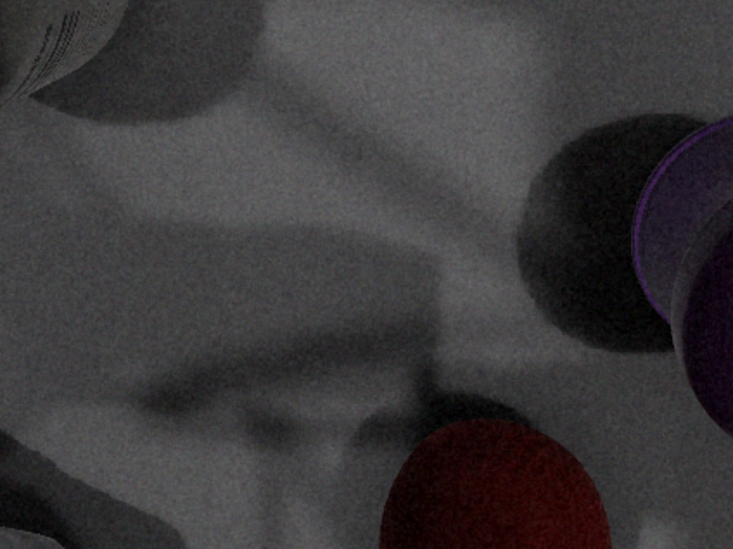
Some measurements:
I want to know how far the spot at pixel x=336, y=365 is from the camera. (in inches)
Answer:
9.7
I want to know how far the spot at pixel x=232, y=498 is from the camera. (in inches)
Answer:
10.1
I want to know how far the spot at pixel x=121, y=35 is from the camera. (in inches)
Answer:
9.1
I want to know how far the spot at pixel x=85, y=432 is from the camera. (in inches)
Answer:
10.0
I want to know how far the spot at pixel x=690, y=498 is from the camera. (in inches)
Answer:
9.9
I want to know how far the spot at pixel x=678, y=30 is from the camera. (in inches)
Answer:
8.8
